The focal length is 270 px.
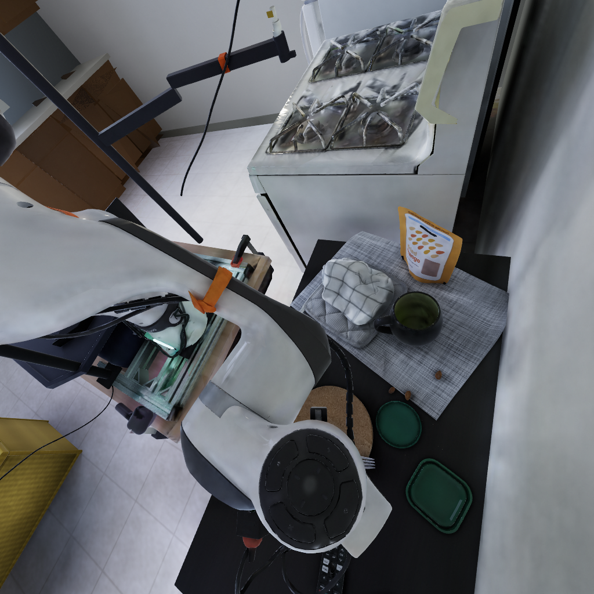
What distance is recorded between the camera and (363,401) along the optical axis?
1.936ft

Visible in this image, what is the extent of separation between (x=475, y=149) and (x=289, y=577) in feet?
5.724

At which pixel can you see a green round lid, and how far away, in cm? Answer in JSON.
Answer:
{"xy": [393, 420], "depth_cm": 55.2}

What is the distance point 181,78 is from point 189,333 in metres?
0.632

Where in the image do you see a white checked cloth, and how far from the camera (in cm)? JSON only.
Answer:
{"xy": [370, 300], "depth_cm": 63.3}

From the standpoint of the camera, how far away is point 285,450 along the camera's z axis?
185 millimetres

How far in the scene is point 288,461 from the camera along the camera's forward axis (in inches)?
7.13

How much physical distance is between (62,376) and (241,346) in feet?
2.650

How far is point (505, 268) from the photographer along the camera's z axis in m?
0.619

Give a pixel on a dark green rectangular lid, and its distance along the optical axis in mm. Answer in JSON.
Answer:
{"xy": [429, 499], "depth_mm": 478}

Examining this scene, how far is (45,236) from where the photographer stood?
17.8cm

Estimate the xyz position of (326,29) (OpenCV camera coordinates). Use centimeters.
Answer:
(12.4, -113.7, 113.0)

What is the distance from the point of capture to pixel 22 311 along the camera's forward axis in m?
0.171

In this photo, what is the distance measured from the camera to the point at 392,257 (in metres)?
0.728

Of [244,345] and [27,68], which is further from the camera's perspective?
[27,68]

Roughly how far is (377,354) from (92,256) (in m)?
0.573

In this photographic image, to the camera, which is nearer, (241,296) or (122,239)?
(122,239)

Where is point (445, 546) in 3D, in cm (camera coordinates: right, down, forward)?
(25.0, 41.9, 44.7)

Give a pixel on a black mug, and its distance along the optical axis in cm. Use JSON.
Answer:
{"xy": [414, 314], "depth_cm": 62.9}

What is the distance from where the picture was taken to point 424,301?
582 millimetres

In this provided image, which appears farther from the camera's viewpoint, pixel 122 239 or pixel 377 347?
pixel 377 347
